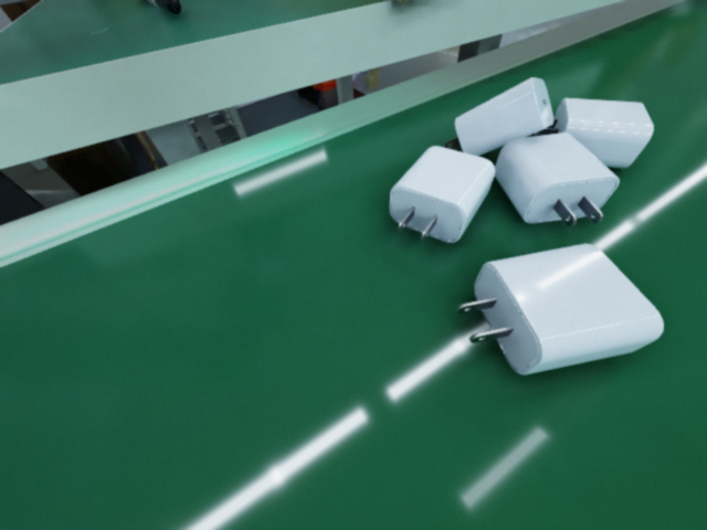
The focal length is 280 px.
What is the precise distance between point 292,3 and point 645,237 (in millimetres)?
292

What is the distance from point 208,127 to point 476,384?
3.027 feet

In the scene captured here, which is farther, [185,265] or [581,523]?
[185,265]

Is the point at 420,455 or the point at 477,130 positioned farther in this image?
the point at 477,130

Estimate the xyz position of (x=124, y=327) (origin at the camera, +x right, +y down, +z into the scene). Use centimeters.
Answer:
(-11.1, 3.0, 13.8)

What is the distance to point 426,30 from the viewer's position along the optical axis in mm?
235

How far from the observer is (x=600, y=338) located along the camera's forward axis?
0.301ft

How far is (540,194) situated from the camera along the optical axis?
0.141 metres

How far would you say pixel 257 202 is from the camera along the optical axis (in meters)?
0.188

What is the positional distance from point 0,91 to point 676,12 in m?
0.658

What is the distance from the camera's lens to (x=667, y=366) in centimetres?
10.8

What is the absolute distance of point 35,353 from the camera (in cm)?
13.3

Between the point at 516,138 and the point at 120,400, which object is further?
the point at 516,138

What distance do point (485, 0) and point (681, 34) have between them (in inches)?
9.88

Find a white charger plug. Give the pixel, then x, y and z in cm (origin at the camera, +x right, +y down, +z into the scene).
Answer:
(525, 104), at (9.0, -8.4, 14.8)

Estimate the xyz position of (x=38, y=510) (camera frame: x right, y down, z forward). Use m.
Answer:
(-0.107, 0.083, 0.096)

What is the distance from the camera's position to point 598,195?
145 millimetres

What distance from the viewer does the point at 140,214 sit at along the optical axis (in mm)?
190
